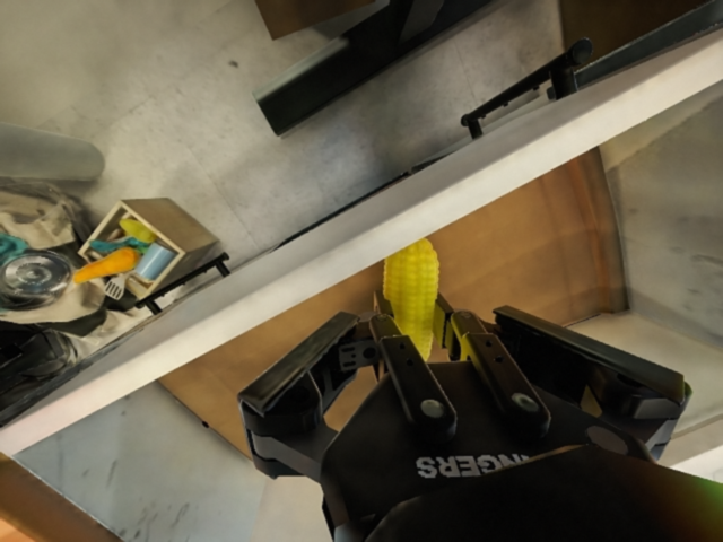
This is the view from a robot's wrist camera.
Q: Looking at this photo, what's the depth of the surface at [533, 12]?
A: 21.1in
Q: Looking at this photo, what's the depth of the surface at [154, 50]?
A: 19.9in
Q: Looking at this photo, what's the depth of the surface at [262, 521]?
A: 7.6in
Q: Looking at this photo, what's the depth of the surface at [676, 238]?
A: 5.6in
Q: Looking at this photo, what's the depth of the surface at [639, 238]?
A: 6.3in
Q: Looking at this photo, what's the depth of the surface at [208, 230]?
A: 24.1in
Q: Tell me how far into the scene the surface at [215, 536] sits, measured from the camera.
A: 6.5in
